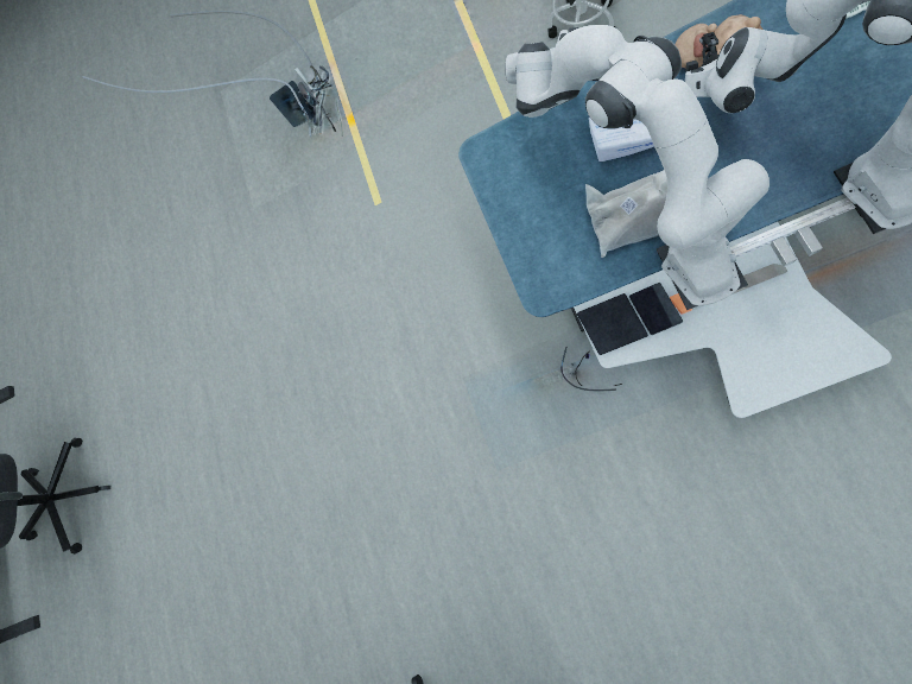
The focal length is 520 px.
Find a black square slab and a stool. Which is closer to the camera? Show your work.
Black square slab: at (608, 322), depth ≈ 209.0 cm
Stool: at (551, 33), depth ≈ 258.9 cm
Depths: 209.0 < 258.9
Closer: black square slab
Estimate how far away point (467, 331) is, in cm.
247.7
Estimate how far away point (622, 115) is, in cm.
109.7
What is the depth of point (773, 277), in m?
1.937
